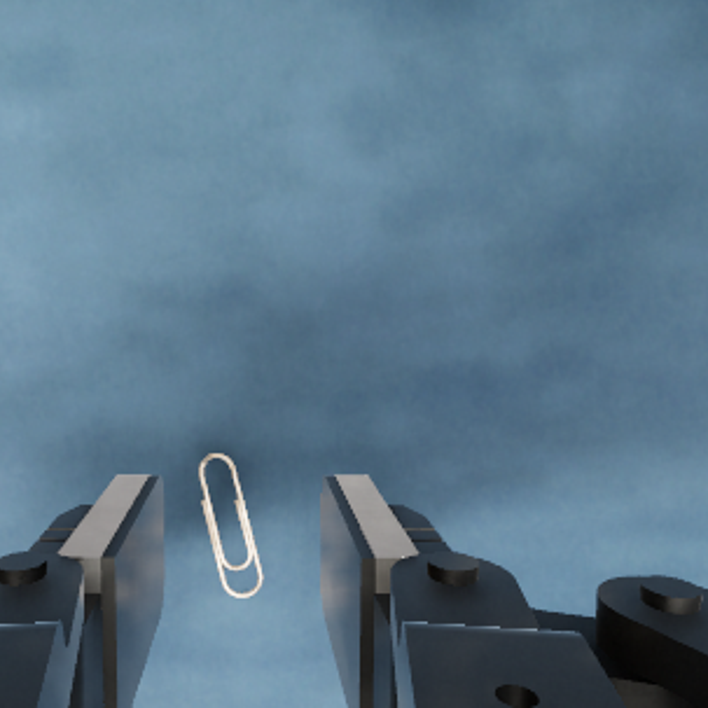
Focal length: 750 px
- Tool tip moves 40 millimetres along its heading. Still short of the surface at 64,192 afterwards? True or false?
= false
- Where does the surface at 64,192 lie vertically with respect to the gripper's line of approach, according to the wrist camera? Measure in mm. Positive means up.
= 56
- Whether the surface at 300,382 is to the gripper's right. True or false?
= true
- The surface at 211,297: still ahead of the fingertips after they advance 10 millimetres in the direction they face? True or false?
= true
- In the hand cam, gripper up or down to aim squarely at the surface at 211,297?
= up
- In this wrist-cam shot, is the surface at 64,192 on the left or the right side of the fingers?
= left
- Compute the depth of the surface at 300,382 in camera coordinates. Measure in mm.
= 136
